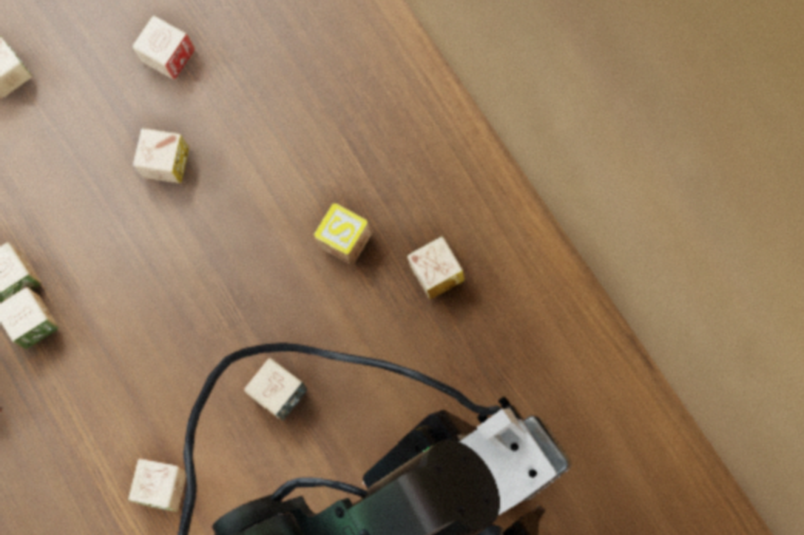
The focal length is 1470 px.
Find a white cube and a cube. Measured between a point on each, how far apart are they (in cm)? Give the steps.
White cube: at (147, 484), depth ≈ 103.5 cm
Cube: at (352, 235), depth ≈ 106.9 cm
Offset across the image ≈ 22.8 cm
Depth offset = 106.9 − 103.5 = 3.4 cm
Total distance = √(offset across the image² + depth offset²) = √(22.8² + 3.4²) = 23.1 cm
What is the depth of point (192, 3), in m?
1.14
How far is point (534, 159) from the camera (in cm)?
105.1
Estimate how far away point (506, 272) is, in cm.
109.2
